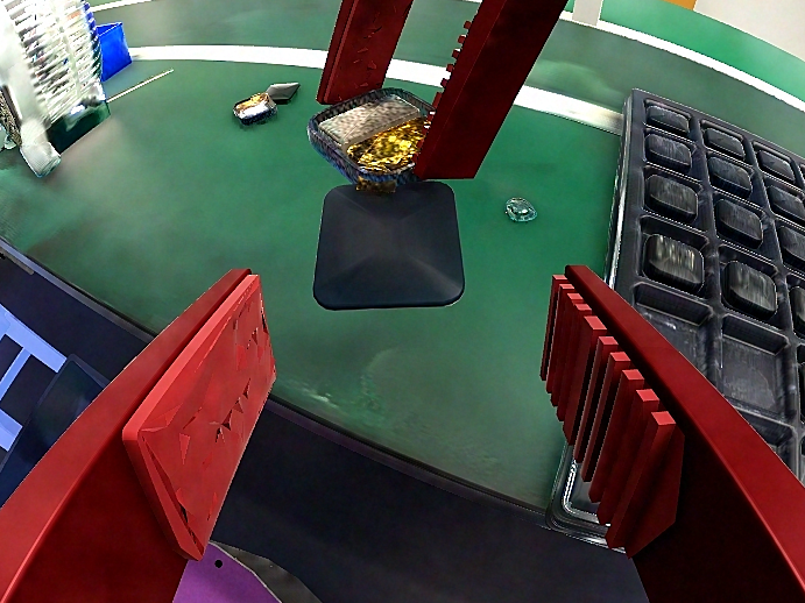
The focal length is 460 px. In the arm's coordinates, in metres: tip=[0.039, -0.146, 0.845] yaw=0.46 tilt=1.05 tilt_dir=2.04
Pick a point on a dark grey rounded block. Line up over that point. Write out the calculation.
Dark grey rounded block: pixel (684, 206)
Where the gripper would land: (421, 569)
Offset right in the image ≈ 0.198 m
Offset up in the image ≈ 0.185 m
Image right, in the arm's axes = (cos(yaw), sin(yaw)) = (cos(0.46), sin(0.46)) = (0.896, 0.444)
Image up, in the arm's axes = (-sin(yaw), cos(yaw)) = (-0.444, 0.896)
Move = offset right × image right + offset up × image up = 0.198 × (0.896, 0.444) + 0.185 × (-0.444, 0.896) = (0.095, 0.254) m
Target = tip + move = (0.039, -0.146) + (0.095, 0.254) = (0.134, 0.108) m
Length of the move = √(0.095² + 0.254²) = 0.271 m
Lined up before moving (within 0.02 m)? 0.271 ≥ 0.02, so no
